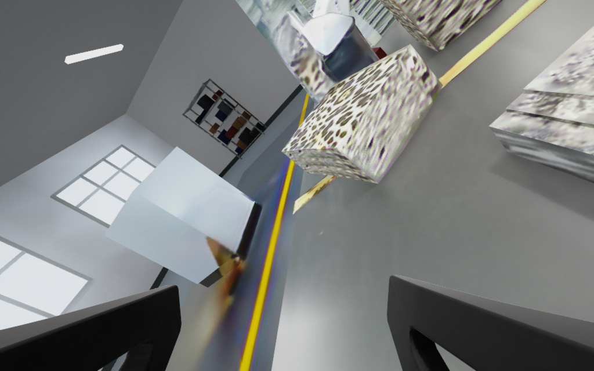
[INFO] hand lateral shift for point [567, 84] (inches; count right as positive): 6.1
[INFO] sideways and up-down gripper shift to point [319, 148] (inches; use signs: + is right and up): (1.2, 1.4)
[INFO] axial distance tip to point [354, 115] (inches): 8.9
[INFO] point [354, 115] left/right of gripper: right
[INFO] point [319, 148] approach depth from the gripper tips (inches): 9.4
